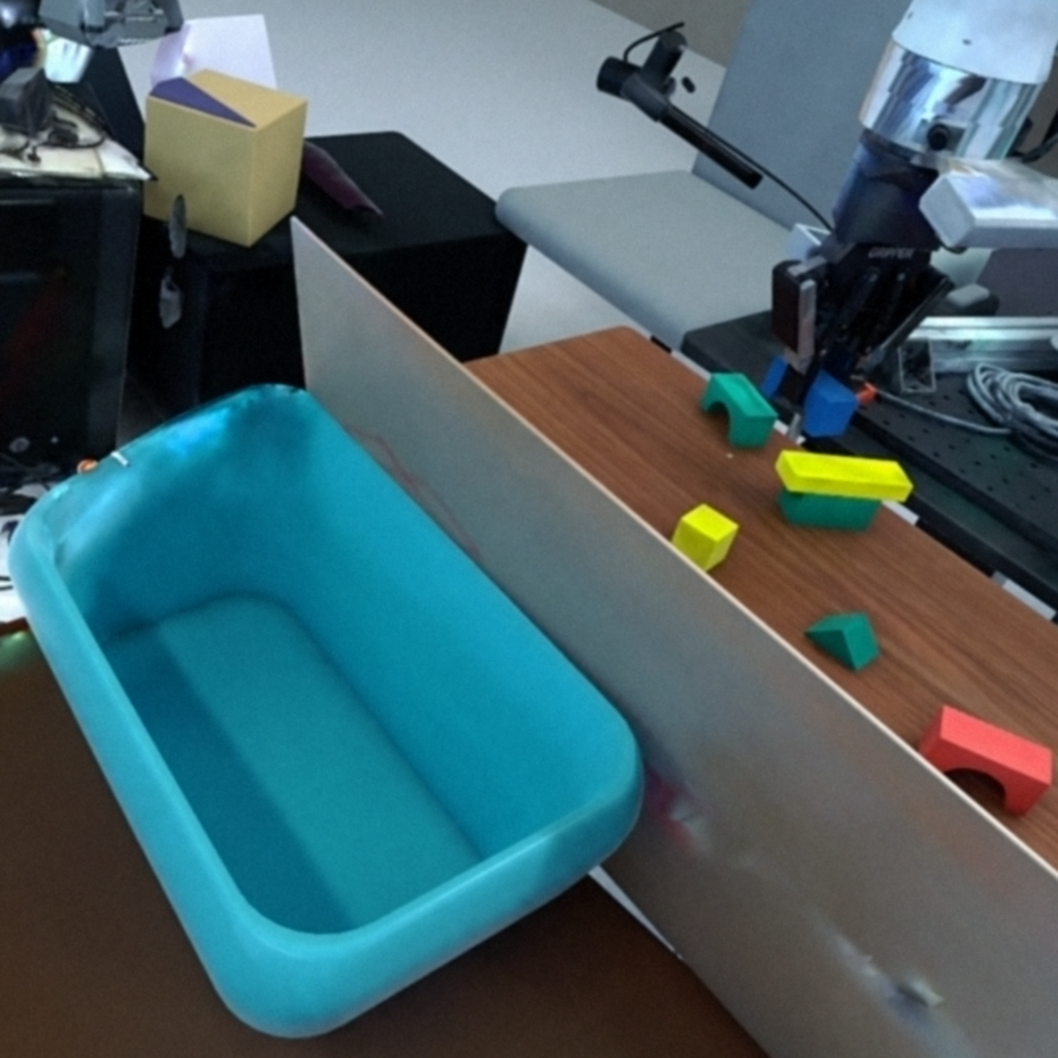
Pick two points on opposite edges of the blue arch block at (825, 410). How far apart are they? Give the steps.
Real span ≈ 4.3 cm
Edge pixels: (812, 436), (840, 383)
Apparent span = sqrt((840 - 812)^2 + (436 - 383)^2) = 60 px
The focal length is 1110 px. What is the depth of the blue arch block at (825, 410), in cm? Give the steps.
Distance from the camera = focal length * real span / apparent span = 1110 * 4.3 / 60 = 79.5 cm
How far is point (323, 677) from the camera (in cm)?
79.4
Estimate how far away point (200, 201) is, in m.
1.710
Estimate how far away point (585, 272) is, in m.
1.806
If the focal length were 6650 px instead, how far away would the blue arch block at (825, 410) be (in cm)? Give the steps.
Distance from the camera = focal length * real span / apparent span = 6650 * 4.3 / 60 = 476.6 cm
